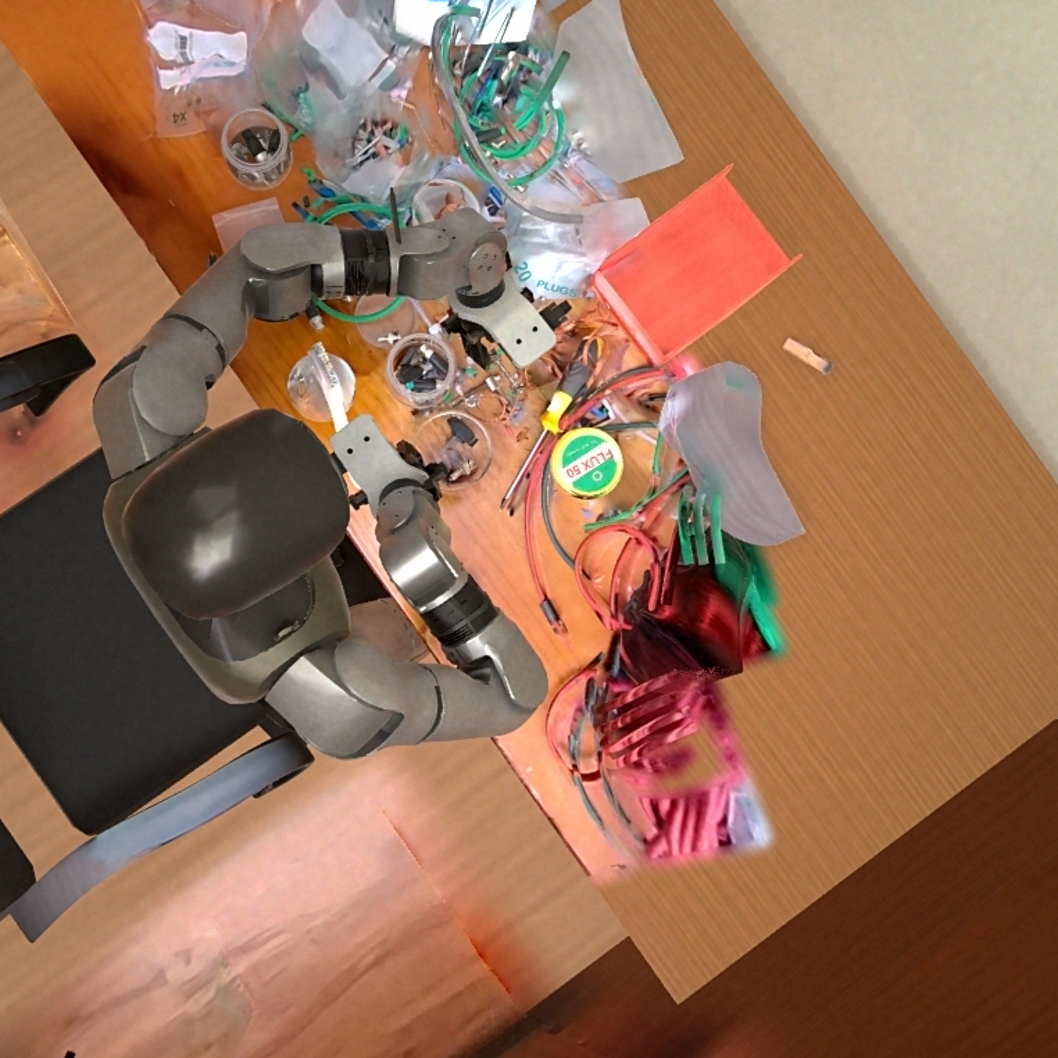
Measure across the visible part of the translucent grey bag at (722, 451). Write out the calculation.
Actual size: about 18.9 cm
Edge pixels: (698, 370), (751, 544)
Apparent size = sqrt((751 - 698)^2 + (544 - 370)^2) = 182 px
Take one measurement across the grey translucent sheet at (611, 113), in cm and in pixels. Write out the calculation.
Actual size: about 18.7 cm
Edge pixels: (572, 15), (637, 177)
Apparent size = sqrt((637 - 572)^2 + (177 - 15)^2) = 175 px
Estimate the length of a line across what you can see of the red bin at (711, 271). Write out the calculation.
Actual size: about 12.1 cm
Edge pixels: (656, 219), (728, 315)
Apparent size = sqrt((728 - 656)^2 + (315 - 219)^2) = 120 px
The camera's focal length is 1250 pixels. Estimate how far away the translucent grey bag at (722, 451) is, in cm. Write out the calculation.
Distance = focal length * actual size / apparent size = 1250 * 18.9 / 182 = 129.8 cm
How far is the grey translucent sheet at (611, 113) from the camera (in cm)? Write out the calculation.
Distance = focal length * actual size / apparent size = 1250 * 18.7 / 175 = 133.6 cm
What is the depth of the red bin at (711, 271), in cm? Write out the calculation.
Distance = focal length * actual size / apparent size = 1250 * 12.1 / 120 = 126.0 cm
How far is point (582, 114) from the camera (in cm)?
133.3
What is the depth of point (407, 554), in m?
1.075
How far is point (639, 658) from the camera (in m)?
1.305
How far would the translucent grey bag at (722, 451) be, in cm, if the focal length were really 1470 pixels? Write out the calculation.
Distance = focal length * actual size / apparent size = 1470 * 18.9 / 182 = 152.7 cm
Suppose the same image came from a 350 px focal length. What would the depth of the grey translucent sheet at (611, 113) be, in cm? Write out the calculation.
Distance = focal length * actual size / apparent size = 350 * 18.7 / 175 = 37.4 cm
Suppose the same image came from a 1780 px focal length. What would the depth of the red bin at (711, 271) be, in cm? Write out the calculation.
Distance = focal length * actual size / apparent size = 1780 * 12.1 / 120 = 179.5 cm
